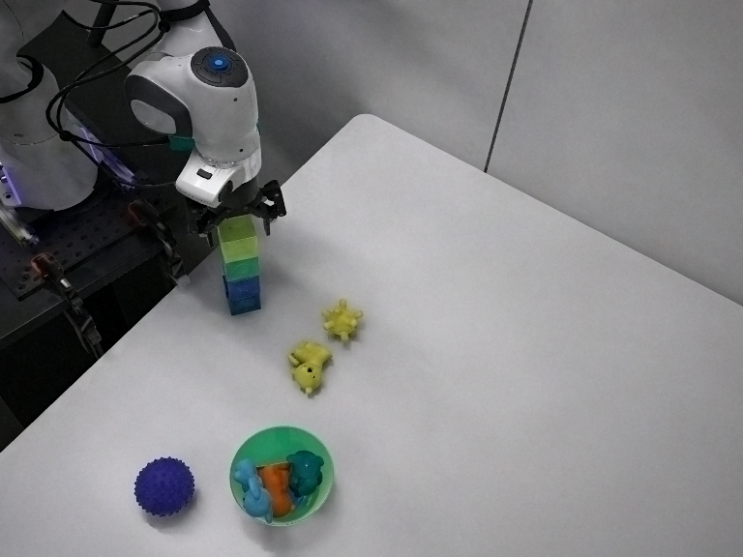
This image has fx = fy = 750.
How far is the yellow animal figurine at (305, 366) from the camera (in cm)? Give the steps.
Physical span ≈ 7.2 cm
Opposite edges: (295, 378), (324, 348)
Span in pixels = sqrt((324 - 295)^2 + (378 - 348)^2) = 42 px
Distance = focal length * physical span / span in pixels = 750 * 7.2 / 42 = 128.6 cm
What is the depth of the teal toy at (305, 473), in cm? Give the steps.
Physical span ≈ 6.4 cm
Opposite edges: (304, 450), (307, 495)
Span in pixels = sqrt((307 - 304)^2 + (495 - 450)^2) = 45 px
Distance = focal length * physical span / span in pixels = 750 * 6.4 / 45 = 106.7 cm
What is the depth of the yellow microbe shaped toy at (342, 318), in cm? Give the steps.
Physical span ≈ 6.1 cm
Opposite edges: (327, 333), (351, 310)
Span in pixels = sqrt((351 - 327)^2 + (333 - 310)^2) = 33 px
Distance = focal length * physical span / span in pixels = 750 * 6.1 / 33 = 138.6 cm
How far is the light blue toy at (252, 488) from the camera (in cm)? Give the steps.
Physical span ≈ 9.1 cm
Opposite edges: (242, 459), (262, 517)
Span in pixels = sqrt((262 - 242)^2 + (517 - 459)^2) = 61 px
Distance = focal length * physical span / span in pixels = 750 * 9.1 / 61 = 111.9 cm
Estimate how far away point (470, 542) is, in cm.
114.0
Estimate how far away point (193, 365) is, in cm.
128.3
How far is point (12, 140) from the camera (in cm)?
116.2
